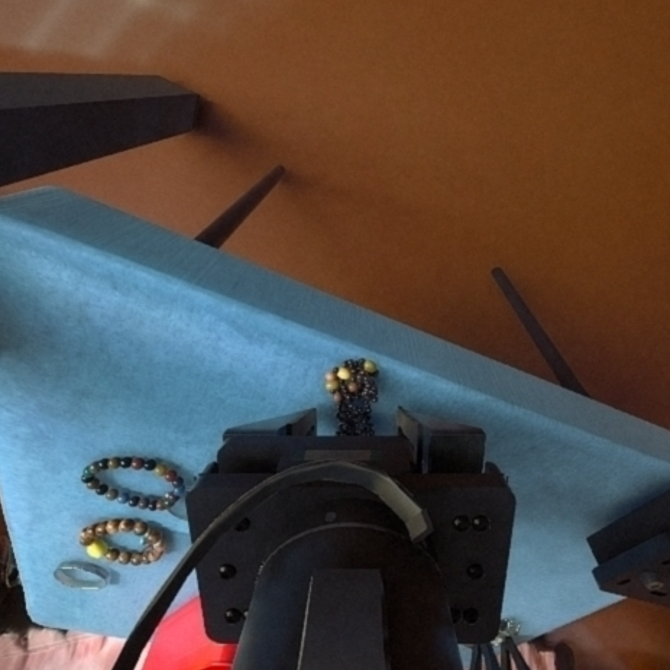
Q1. I'd like the distance from the camera to the black bead necklace @ (356, 388). In metres, please. Format: JSON
A1. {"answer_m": 0.201}

Q2. What's the z-distance of the silver bangle @ (88, 567) from the camera in metres? Format: JSON
A2. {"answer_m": 0.372}

Q3. Estimate how far from the lens the multicolour bead bracelet @ (133, 501) is. In metres, please. Format: JSON
A3. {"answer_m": 0.286}

Q4. How far does the camera sit from the brown large bead bracelet @ (123, 557) in metres? Format: JSON
A4. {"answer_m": 0.345}

Q5. Length of the straight line joining the black bead necklace @ (356, 388) and the multicolour bead bracelet @ (133, 501) in metres? Format: JSON
A5. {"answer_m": 0.208}

Q6. Can you tell if pixel (167, 540) is more than 0.52m away from the camera? Format: JSON
A6. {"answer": false}

Q7. Camera-to-pixel (32, 359) range in metres? Format: JSON
A7. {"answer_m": 0.217}

